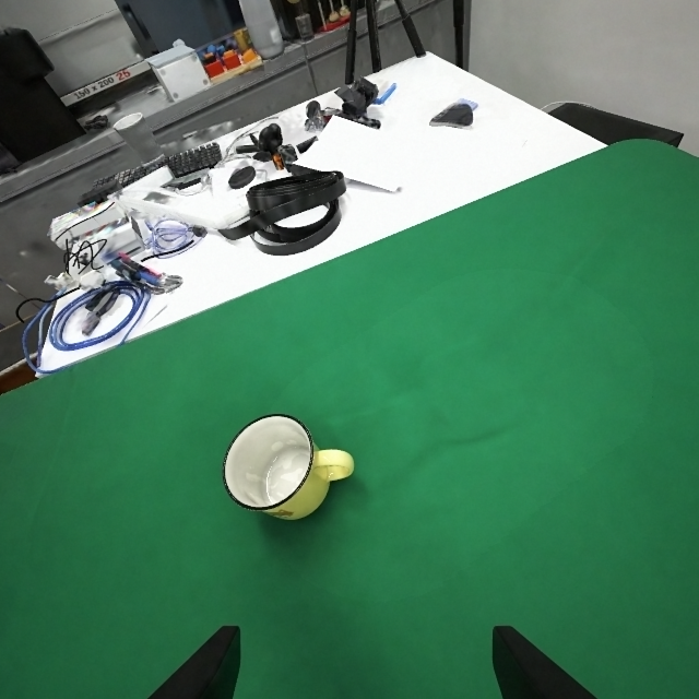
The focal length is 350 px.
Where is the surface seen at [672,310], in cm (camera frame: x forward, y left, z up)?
(43.5, -39.8, 4.8)

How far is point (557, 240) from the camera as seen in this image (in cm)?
54.2

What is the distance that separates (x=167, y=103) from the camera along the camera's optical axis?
130.4 cm

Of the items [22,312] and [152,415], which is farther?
[22,312]

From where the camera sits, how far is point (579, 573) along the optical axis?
313 millimetres

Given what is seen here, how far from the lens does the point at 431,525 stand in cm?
36.1

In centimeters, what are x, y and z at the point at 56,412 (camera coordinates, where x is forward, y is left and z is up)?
(57.3, 47.6, -10.2)

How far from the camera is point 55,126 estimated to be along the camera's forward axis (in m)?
1.252

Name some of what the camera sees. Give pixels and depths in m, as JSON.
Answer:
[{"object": "white paper sheet", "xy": [367, 163], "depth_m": 0.813}, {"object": "black coiled strap", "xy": [277, 208], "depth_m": 0.668}, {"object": "purple cable", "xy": [150, 245], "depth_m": 0.844}, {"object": "yellow mug", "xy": [276, 459], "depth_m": 0.429}, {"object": "blue cable", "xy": [126, 284], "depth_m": 0.772}]

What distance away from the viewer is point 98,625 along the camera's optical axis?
0.375m

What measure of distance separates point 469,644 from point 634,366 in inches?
13.46

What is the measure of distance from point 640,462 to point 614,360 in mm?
121

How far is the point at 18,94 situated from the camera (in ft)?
3.811

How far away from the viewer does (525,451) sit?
381mm

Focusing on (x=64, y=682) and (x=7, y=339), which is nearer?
(x=64, y=682)

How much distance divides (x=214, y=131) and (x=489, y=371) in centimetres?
148.9

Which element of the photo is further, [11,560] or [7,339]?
[7,339]

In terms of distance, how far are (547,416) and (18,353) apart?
1.372m
